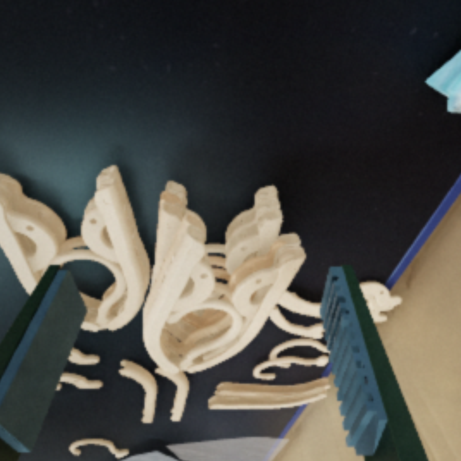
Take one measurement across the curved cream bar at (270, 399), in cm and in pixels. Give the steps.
Actual span ≈ 12.9 cm
Opposite edges: (208, 405), (326, 395)
Apparent span = √((326 − 208)² + (405 − 395)²) = 118 px
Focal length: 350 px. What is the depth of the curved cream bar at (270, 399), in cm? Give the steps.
Distance from the camera = focal length × actual span ÷ apparent span = 350 × 12.9 ÷ 118 = 38.3 cm
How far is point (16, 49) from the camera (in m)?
0.150
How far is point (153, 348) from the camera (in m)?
0.218
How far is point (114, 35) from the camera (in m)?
0.151
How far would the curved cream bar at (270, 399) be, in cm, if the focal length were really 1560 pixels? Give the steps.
Distance from the camera = focal length × actual span ÷ apparent span = 1560 × 12.9 ÷ 118 = 170.5 cm
